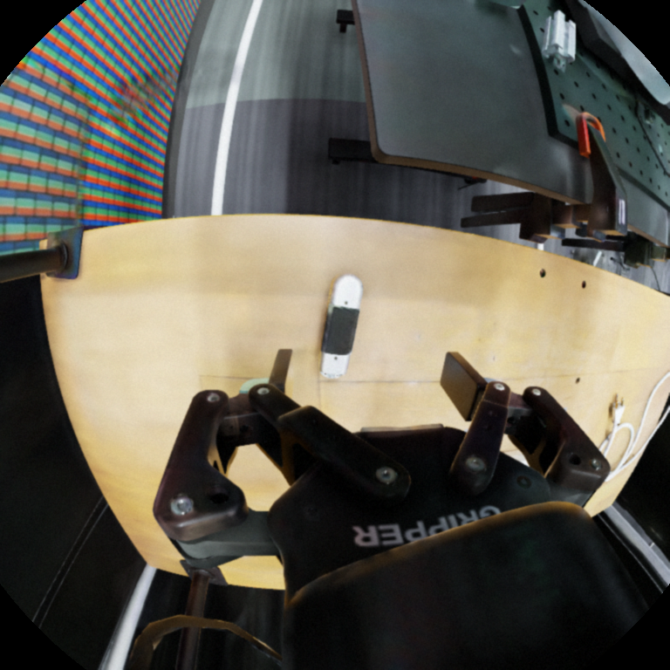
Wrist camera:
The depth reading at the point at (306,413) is 9 centimeters.
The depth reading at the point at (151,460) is 27 centimeters.
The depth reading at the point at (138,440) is 27 centimeters.
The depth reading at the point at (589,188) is 15 centimeters.
